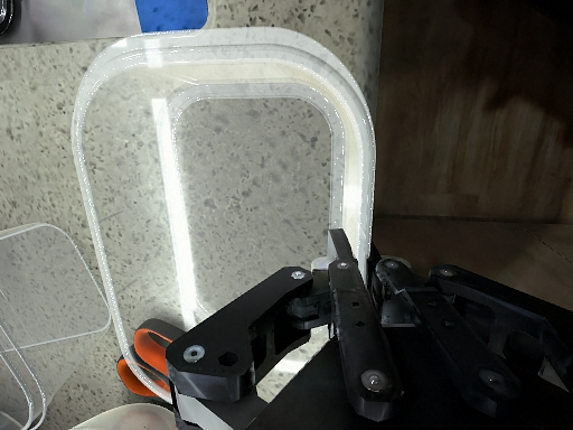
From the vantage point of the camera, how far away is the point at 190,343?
8.8 cm

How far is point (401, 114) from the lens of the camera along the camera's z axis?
0.966 m

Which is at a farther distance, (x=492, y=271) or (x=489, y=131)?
(x=489, y=131)

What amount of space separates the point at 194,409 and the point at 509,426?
0.071 m

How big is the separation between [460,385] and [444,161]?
1.037 m

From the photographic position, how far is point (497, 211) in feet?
3.304

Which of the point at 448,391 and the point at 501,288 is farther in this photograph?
the point at 501,288

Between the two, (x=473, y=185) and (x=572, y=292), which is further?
(x=473, y=185)

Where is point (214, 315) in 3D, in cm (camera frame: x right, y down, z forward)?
(-2.2, 3.1, 9.9)

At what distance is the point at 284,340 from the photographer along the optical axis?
120 mm

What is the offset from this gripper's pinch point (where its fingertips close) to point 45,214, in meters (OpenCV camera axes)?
(-0.210, -0.017, 0.068)

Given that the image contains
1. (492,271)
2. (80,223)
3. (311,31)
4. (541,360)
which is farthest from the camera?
(492,271)

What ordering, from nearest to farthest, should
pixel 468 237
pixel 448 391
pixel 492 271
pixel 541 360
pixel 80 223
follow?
1. pixel 448 391
2. pixel 541 360
3. pixel 80 223
4. pixel 492 271
5. pixel 468 237

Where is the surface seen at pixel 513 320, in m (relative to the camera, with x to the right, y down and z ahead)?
(0.071, 0.033, 0.101)

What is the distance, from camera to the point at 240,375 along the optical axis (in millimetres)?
78

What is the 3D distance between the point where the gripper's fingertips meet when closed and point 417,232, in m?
0.764

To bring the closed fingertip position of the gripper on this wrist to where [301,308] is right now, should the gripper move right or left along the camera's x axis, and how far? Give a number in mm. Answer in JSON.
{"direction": "left", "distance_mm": 26}

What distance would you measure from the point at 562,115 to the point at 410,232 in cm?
54.2

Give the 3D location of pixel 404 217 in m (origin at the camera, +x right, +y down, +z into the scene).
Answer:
(0.388, 0.009, 1.063)

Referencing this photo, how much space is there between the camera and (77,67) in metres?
0.200

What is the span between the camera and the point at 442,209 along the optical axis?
1.034 m

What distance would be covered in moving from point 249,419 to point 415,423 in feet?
0.122

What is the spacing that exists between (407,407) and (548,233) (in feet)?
3.302

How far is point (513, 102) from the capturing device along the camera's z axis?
2.978ft

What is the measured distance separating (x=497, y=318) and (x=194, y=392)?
9.5 centimetres

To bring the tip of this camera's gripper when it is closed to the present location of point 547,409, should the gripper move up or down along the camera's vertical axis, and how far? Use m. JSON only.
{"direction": "down", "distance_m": 0.027}

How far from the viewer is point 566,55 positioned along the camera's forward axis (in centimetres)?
85.3
